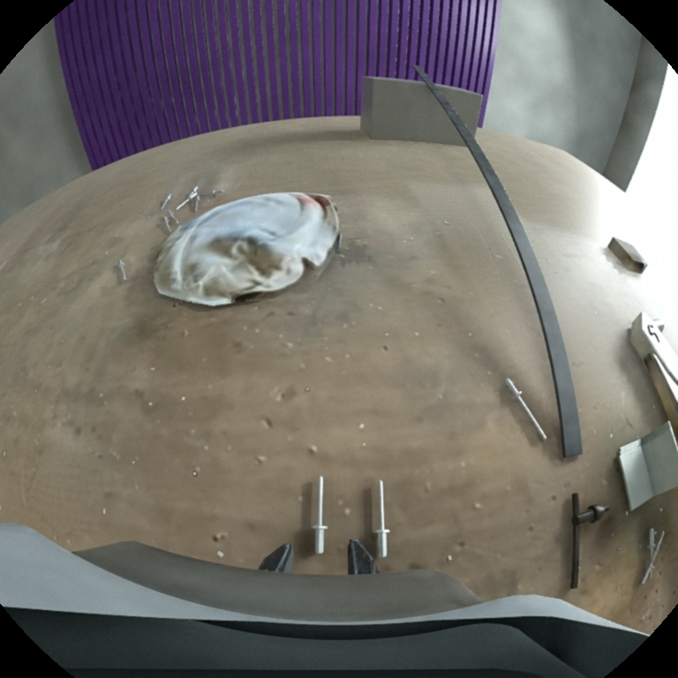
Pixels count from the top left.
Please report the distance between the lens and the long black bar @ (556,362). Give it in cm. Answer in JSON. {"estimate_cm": 16.4}
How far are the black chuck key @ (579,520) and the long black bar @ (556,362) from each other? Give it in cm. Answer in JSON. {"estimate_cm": 10.5}
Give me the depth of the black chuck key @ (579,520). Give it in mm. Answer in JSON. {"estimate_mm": 108}
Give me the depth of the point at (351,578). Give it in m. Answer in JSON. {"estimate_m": 0.021}
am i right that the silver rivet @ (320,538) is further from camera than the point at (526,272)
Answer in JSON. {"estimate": false}
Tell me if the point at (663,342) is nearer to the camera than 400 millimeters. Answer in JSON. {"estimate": true}
